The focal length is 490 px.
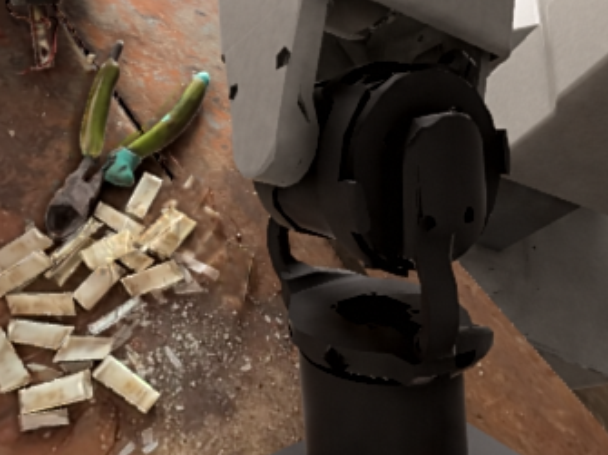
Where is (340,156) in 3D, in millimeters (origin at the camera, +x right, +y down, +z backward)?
(8, -21, -141)

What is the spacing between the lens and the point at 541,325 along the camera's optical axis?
2.551 ft

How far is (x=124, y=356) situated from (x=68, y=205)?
0.354 feet

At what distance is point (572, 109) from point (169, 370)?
444 millimetres

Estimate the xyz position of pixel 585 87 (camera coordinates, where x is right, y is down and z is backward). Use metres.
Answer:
(0.247, -0.135, -0.498)

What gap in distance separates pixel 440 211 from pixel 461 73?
1.85 inches

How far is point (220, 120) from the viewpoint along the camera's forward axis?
1.343 feet

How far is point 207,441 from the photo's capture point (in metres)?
0.314

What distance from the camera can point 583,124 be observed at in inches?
21.15

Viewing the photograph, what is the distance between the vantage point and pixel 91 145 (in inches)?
13.40

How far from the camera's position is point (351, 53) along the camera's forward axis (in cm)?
23.2

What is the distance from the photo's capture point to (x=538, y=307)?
0.788 m

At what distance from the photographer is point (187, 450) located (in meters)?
0.308

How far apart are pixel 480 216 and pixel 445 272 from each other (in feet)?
0.080

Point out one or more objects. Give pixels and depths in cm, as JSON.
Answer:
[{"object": "green handled pliers", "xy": [60, 223], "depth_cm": 32.4}, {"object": "slot insulator", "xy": [46, 392], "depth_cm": 28.5}]
